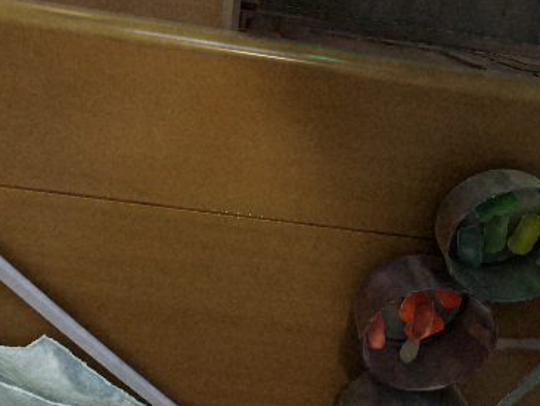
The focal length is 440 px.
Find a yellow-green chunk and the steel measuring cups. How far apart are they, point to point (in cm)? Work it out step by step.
Yellow-green chunk: at (523, 244), depth ≈ 22.5 cm
Steel measuring cups: at (515, 276), depth ≈ 23.0 cm
Gap across the image ≈ 1.8 cm
Depth gap = 23.0 − 22.5 = 0.5 cm
Total distance = √(gap across the image² + depth gap²) = √(1.8² + 0.5²) = 1.9 cm
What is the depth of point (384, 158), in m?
0.218
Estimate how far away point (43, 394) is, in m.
0.264
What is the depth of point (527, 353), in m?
0.274
